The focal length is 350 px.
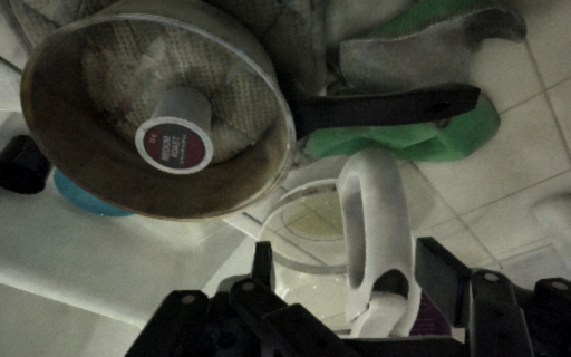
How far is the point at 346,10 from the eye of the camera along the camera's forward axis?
8.78 inches

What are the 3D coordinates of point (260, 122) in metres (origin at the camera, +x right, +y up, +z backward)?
(-0.019, 0.043, -0.270)

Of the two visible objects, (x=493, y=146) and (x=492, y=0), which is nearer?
(x=492, y=0)

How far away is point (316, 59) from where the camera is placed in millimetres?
235

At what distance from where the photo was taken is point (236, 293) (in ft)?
0.359

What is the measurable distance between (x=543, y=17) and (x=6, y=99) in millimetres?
383

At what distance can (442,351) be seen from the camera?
0.088 metres

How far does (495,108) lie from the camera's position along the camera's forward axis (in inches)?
10.89

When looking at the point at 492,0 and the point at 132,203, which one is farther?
the point at 132,203

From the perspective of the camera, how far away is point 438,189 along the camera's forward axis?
349 mm

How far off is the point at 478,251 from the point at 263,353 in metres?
0.422

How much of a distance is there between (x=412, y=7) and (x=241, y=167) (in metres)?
0.165

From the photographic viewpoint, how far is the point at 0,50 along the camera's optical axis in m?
0.240

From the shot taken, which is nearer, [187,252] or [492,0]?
[492,0]

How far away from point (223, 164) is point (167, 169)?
2.41 inches

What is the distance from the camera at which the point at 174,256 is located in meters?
0.744

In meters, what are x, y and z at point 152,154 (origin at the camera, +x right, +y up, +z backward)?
(-0.089, 0.016, -0.235)
